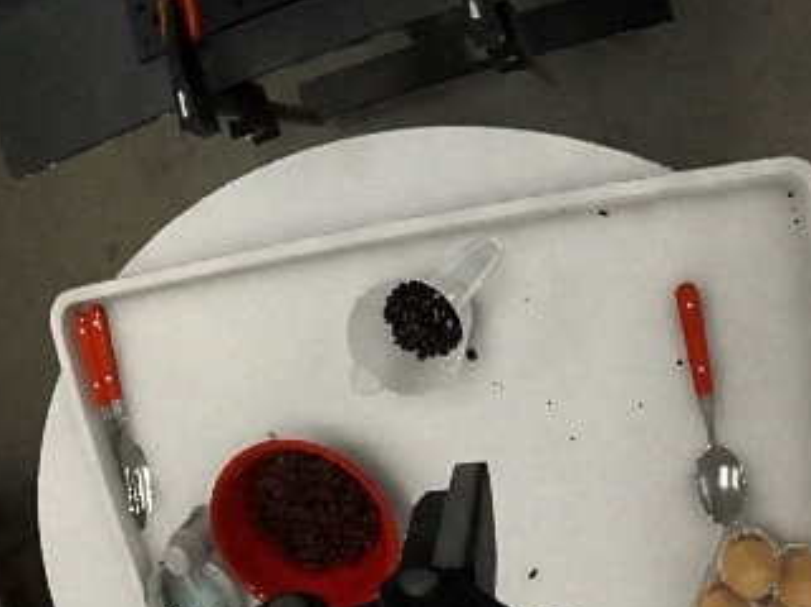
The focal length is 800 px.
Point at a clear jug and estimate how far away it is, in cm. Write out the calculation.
Location: (402, 375)
Opposite edges: (409, 273), (453, 376)
Size in the image = √((453 - 409)² + (376 - 273)²) = 112 px
Actual size ≈ 7.9 cm
Depth = focal length · actual size / size in the image = 800 · 7.9 / 112 = 56.4 cm
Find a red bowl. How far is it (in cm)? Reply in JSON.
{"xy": [241, 547], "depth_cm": 63.0}
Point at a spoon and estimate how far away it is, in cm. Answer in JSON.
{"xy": [726, 471], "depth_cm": 61.2}
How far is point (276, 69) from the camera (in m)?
0.498
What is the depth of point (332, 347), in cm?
62.3
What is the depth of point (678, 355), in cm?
59.8
